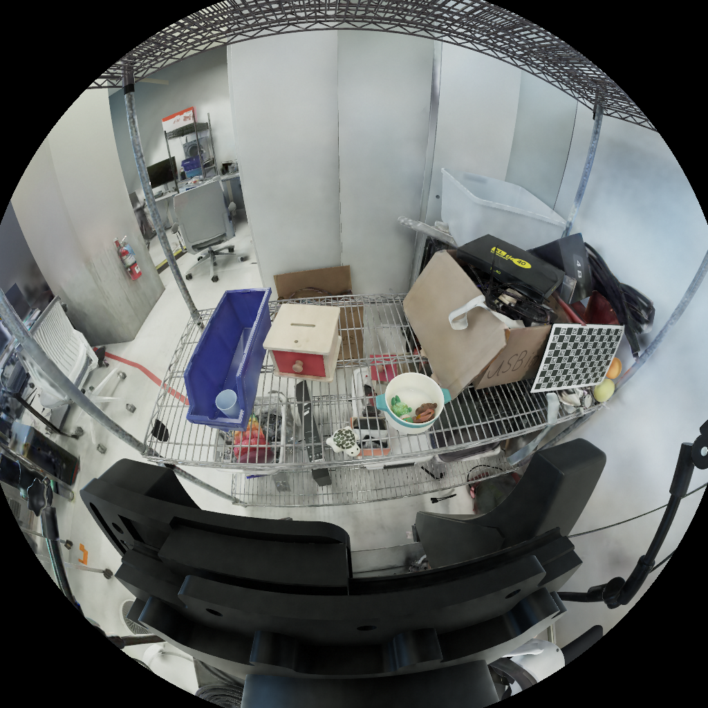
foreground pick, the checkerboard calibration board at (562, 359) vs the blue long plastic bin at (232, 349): the checkerboard calibration board
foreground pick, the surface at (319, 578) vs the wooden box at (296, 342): the surface at (319, 578)
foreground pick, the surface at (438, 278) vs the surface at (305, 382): the surface at (438, 278)
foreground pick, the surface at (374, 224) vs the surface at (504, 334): the surface at (504, 334)
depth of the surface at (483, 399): 70.9 cm
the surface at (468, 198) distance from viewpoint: 72.6 cm
